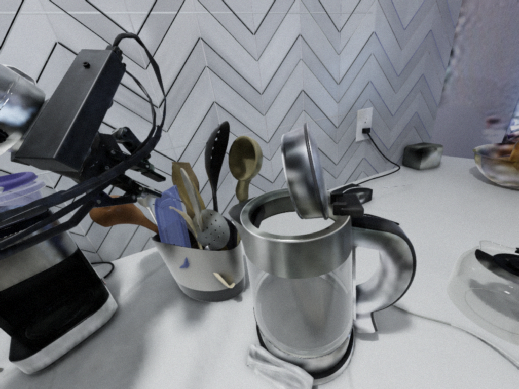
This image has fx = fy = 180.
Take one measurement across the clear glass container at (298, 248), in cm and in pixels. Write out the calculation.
True size ≈ 26.3 cm
Edge pixels: (253, 197), (373, 332)
Size in pixels = √((373 - 253)² + (332 - 197)²) = 181 px
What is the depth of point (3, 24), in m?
0.355
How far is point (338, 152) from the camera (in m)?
0.754
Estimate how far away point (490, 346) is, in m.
0.261
